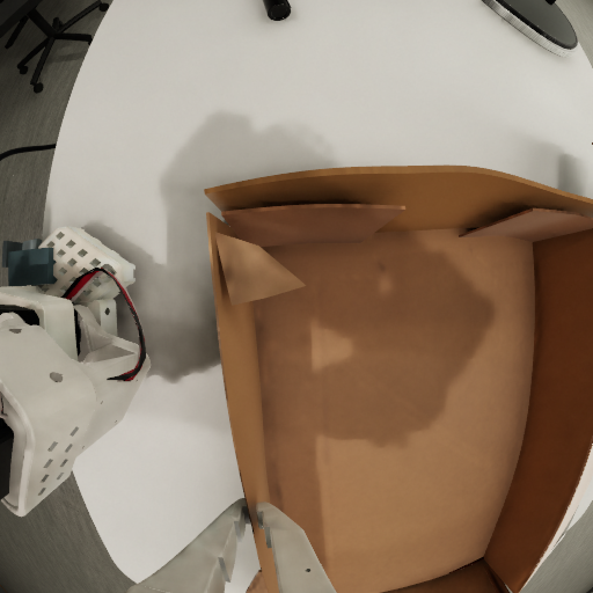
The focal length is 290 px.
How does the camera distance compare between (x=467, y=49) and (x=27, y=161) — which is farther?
(x=27, y=161)

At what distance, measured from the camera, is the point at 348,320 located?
0.146 meters

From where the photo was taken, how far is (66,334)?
3.79 inches

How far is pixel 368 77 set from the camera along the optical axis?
144 mm

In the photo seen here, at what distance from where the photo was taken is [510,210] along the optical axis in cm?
11.1

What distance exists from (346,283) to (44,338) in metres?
0.130

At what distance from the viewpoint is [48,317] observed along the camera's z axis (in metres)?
0.085

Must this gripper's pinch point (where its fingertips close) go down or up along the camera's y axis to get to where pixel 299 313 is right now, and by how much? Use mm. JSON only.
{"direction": "up", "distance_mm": 78}

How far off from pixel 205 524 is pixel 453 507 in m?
0.178

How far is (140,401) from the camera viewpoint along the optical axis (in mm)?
149

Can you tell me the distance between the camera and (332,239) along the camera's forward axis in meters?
0.134

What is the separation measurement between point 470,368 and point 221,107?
21.3 cm

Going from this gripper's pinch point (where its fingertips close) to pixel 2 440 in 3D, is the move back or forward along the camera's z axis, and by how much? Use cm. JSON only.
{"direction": "back", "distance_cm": 6.7}

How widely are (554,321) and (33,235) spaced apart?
147.6cm

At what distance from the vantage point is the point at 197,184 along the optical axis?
145mm

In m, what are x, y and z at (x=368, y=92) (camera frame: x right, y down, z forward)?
(0.044, -0.125, 0.145)

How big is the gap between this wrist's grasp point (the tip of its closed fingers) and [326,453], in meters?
0.051

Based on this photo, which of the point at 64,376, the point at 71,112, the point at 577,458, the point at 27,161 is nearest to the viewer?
the point at 64,376

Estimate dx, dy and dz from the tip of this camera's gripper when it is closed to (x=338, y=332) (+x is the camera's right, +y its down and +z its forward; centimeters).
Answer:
(2.6, -6.8, 4.4)

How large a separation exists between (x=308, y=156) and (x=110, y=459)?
22.9cm

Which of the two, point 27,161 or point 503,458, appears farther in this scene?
point 27,161

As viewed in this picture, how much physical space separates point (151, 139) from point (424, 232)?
0.548 ft

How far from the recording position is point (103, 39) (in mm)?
137

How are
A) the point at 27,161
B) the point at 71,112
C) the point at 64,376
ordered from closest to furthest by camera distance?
1. the point at 64,376
2. the point at 71,112
3. the point at 27,161

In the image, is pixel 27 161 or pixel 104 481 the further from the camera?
pixel 27 161

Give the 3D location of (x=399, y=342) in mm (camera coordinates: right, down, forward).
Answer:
(54, 24, 148)

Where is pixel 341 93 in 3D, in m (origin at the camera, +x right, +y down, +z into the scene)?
(0.027, -0.121, 0.145)
